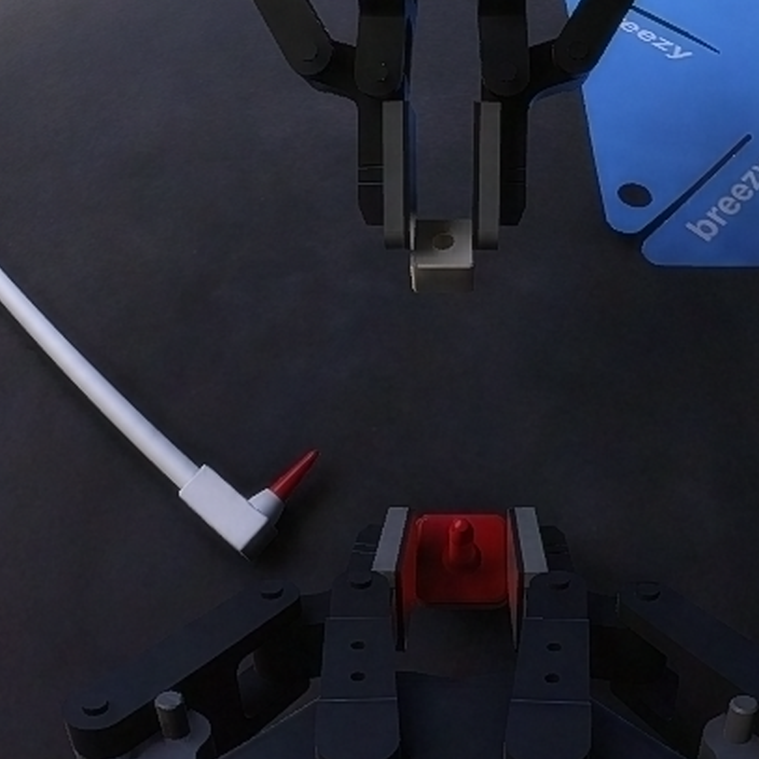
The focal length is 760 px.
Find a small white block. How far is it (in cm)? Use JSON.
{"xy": [446, 243], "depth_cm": 20.4}
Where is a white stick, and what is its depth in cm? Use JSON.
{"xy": [254, 524], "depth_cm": 20.4}
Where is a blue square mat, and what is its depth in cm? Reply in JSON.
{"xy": [668, 90], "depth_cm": 33.6}
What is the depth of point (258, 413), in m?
0.24
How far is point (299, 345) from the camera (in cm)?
25.6
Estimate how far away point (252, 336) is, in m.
0.26
